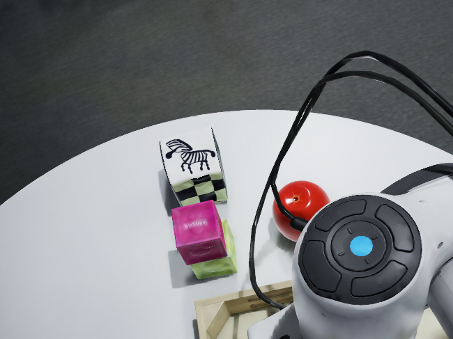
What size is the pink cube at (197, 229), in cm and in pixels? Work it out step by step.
Real size: about 7.4 cm
Opposite edges: (192, 204), (204, 261)
Size in pixels = sqrt((204 - 192)^2 + (261 - 204)^2) = 58 px
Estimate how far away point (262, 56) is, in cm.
195.6
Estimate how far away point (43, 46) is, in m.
2.17
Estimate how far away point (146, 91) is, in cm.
197.0
